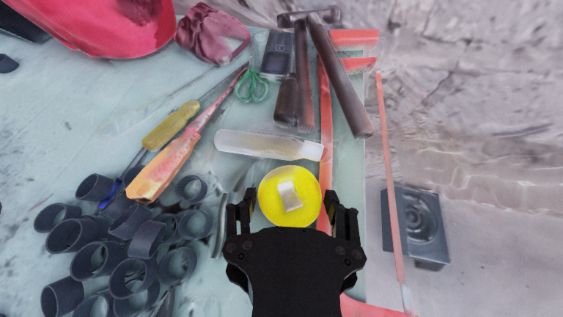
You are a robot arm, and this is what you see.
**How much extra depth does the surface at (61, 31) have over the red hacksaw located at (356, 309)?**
0.091 m

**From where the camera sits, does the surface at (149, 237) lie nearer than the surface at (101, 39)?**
yes

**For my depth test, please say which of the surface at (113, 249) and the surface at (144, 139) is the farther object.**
the surface at (144, 139)

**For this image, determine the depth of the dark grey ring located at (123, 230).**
0.142 m

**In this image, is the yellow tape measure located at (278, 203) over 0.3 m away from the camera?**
no

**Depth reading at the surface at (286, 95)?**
0.219 m

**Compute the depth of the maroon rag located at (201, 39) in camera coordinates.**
0.272 m

